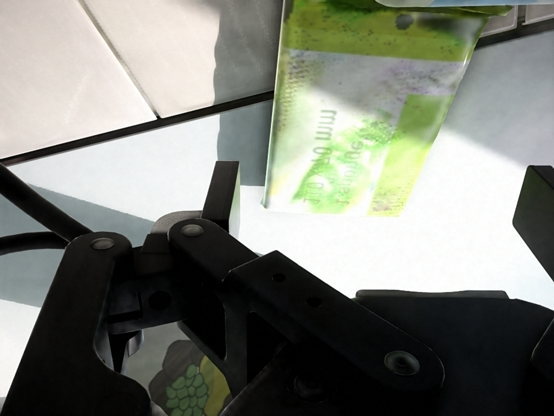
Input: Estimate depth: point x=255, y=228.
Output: approx. 30.4 centimeters
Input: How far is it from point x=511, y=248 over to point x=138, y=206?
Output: approx. 22.7 centimeters
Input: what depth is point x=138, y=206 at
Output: approx. 28.6 centimeters
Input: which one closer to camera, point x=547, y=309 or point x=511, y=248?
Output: point x=547, y=309
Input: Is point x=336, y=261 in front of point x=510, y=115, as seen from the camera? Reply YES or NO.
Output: NO
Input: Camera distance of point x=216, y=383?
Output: approx. 29.7 centimeters
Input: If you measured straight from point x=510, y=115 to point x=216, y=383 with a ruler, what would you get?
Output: approx. 20.8 centimeters
